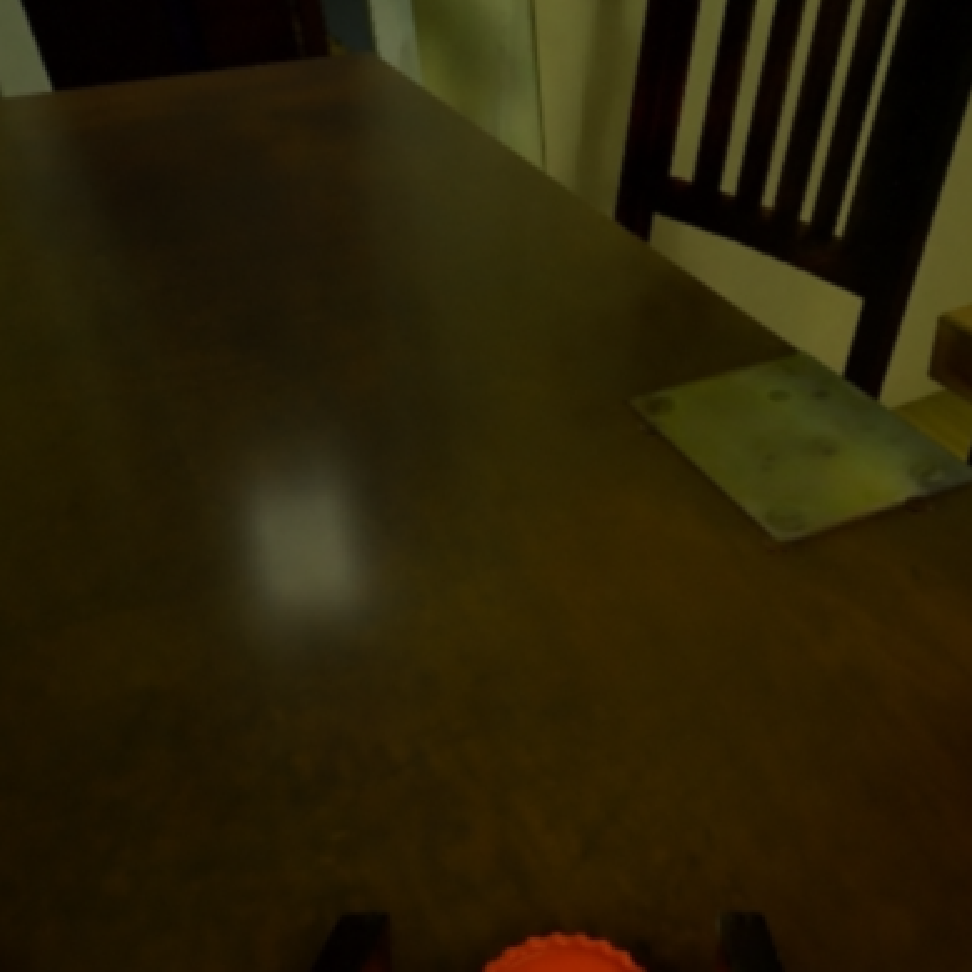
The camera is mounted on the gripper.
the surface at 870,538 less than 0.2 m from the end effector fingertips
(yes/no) yes
